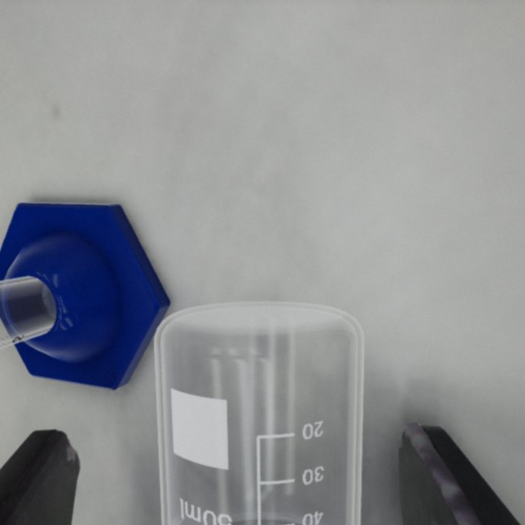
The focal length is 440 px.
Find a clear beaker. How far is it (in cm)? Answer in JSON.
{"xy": [231, 435], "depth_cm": 7.2}
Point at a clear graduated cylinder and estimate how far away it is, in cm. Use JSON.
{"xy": [73, 332], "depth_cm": 11.2}
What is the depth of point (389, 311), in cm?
10.3
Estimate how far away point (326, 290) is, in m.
0.107
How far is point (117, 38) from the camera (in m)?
0.111
